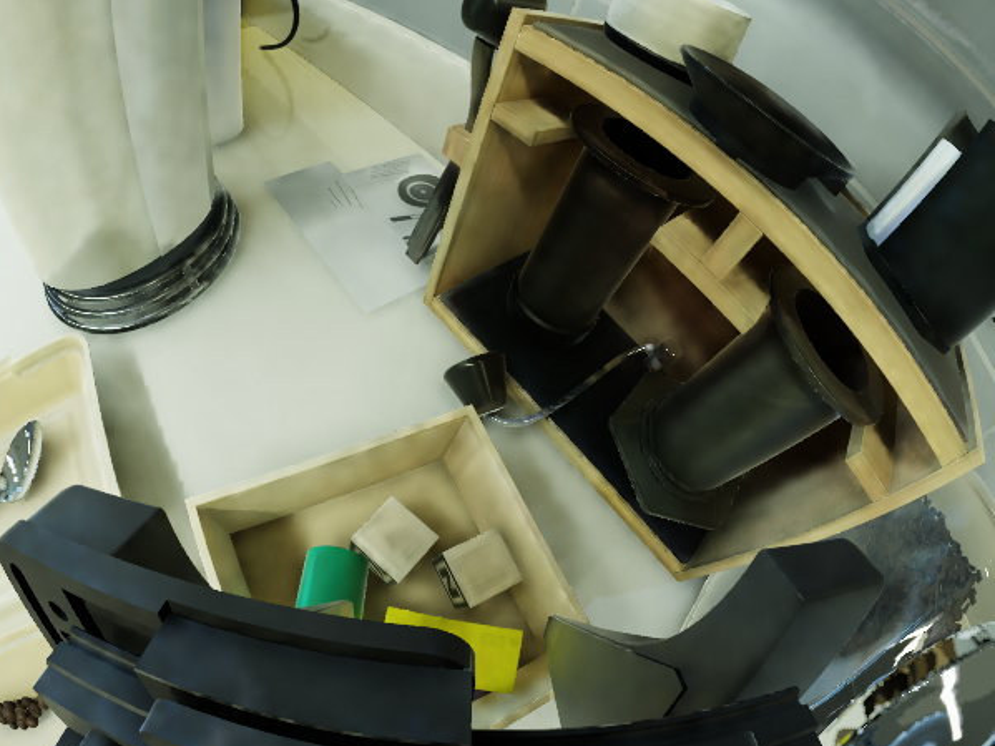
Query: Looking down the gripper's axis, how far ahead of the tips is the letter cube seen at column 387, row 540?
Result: 4.8 centimeters
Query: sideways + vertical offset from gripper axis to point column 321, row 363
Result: left: 8.5 centimeters, up: 4.7 centimeters
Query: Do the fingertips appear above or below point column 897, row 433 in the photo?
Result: below
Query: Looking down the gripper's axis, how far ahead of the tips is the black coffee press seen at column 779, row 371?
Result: 4.7 centimeters
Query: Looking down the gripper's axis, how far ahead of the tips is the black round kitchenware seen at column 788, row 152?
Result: 1.6 centimeters
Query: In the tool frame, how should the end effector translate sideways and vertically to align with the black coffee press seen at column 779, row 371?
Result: right: 13.6 centimeters, up: 7.7 centimeters
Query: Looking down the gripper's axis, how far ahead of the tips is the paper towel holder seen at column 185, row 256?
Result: 14.8 centimeters
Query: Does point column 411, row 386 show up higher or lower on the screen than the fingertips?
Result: higher
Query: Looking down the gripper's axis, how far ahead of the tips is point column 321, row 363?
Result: 14.6 centimeters
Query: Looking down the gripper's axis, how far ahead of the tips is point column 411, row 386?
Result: 15.0 centimeters
